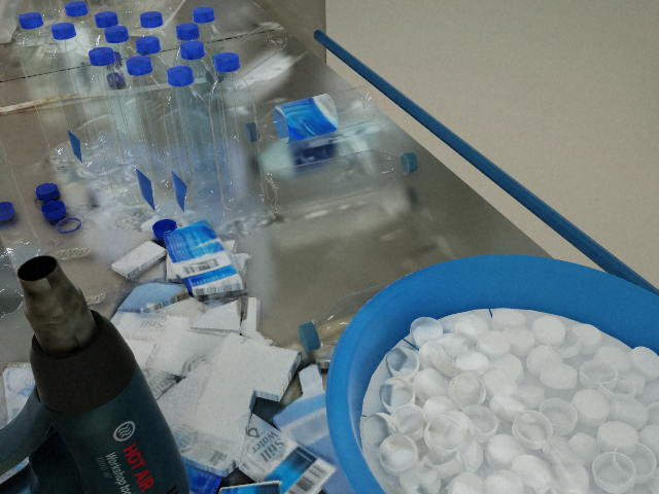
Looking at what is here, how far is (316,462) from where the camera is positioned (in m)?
0.571

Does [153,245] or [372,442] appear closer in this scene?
[372,442]

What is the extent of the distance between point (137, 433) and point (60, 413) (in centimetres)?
5.5

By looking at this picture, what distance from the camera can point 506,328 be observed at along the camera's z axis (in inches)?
23.78

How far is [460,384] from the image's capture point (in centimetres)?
56.3

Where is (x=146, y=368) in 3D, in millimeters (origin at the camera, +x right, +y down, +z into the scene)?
(-177, 118, 644)

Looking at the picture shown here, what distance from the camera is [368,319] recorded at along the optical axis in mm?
573

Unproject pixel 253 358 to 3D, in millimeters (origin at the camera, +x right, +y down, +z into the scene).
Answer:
(-75, 110, 657)

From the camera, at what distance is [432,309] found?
0.633 metres

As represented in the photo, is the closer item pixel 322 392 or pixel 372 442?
pixel 372 442

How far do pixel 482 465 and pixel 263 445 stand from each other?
7.47 inches

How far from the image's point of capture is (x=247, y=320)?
708mm

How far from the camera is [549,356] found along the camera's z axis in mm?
583

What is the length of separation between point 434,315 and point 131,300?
1.074 ft

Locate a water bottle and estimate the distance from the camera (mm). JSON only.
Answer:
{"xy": [180, 127], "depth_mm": 739}

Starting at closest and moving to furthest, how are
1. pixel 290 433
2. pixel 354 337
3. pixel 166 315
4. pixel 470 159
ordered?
1. pixel 354 337
2. pixel 290 433
3. pixel 166 315
4. pixel 470 159

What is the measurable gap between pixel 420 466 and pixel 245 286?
319 millimetres

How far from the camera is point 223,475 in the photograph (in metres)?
0.563
